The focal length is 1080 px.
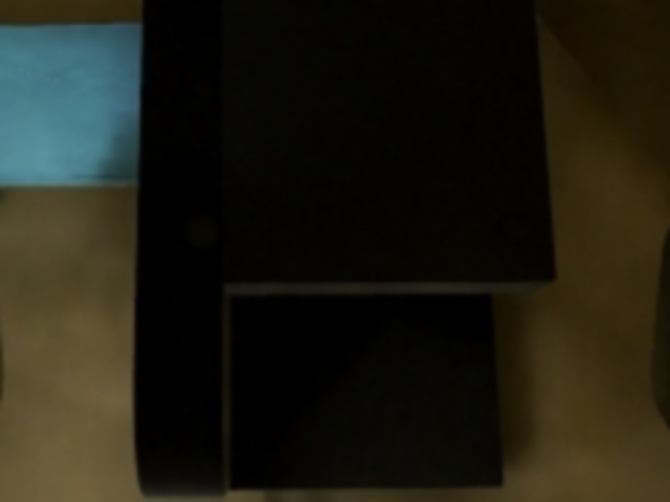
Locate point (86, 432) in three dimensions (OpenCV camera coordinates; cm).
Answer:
(-3.7, 2.7, 16.4)

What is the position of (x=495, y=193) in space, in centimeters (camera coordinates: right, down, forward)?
(1.8, -0.6, 12.1)

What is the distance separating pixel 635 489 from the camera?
0.158 metres

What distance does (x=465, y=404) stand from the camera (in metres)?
0.150

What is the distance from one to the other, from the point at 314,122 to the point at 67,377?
68mm

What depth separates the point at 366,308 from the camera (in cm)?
15.2

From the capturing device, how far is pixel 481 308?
15.3 cm

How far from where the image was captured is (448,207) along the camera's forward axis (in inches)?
4.73

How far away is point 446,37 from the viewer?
12.3 centimetres

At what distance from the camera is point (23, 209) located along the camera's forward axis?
17.1 centimetres

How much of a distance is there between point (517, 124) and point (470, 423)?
4.6cm

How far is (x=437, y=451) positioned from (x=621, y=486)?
0.094 feet

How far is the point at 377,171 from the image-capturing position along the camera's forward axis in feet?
0.394

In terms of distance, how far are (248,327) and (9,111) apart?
0.043 m

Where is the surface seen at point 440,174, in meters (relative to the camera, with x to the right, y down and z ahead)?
(0.012, -0.009, 0.121)

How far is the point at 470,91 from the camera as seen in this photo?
12.3 cm
